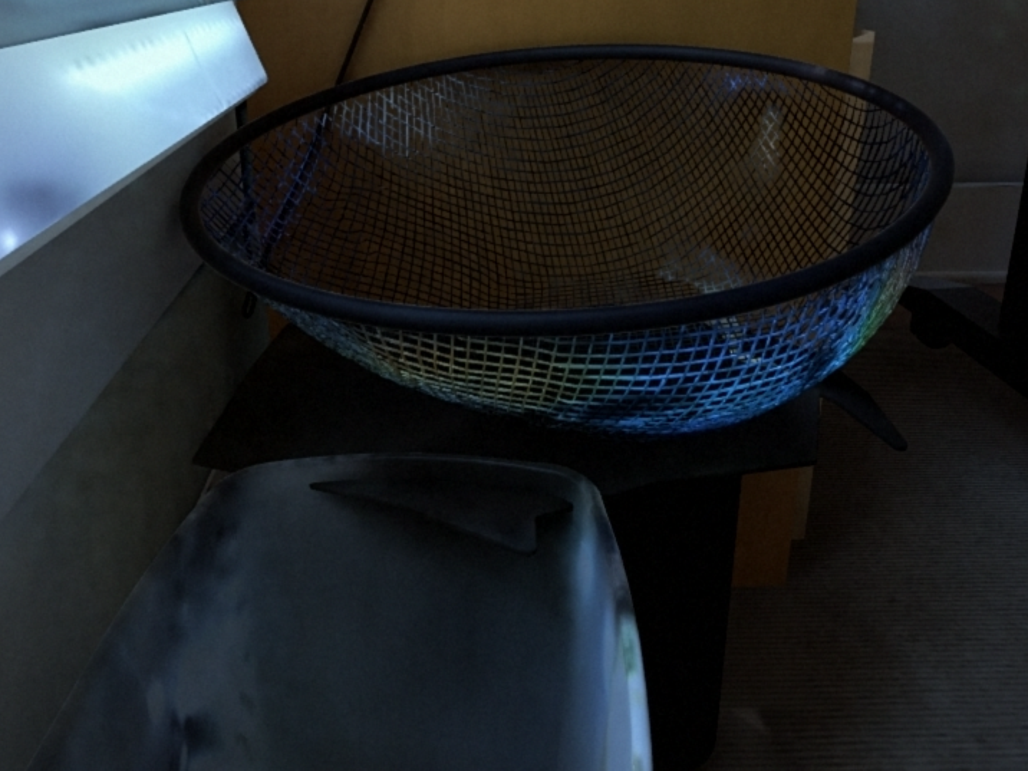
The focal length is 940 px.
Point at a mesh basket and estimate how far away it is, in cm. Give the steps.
Pixel: (289, 299)
Edges: (179, 224), (921, 254)
Size in the image = √((921 - 179)² + (254 - 224)²) = 743 px
Physical size ≈ 34.8 cm
Distance = focal length · physical size / size in the image = 940 · 34.8 / 743 = 44.0 cm
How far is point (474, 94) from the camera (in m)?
0.693
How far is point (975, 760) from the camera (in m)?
0.662
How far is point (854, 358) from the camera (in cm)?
131.9
